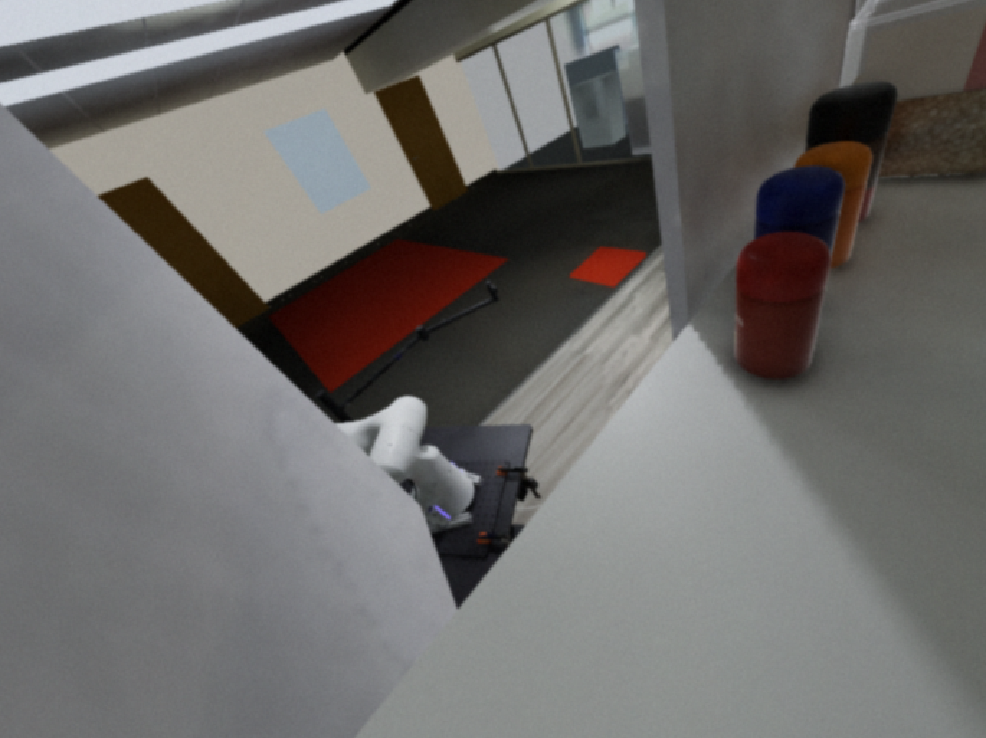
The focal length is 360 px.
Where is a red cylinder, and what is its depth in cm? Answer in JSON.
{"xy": [782, 262], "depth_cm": 18.3}
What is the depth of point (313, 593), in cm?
26.0
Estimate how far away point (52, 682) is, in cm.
12.1
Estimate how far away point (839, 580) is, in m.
0.15
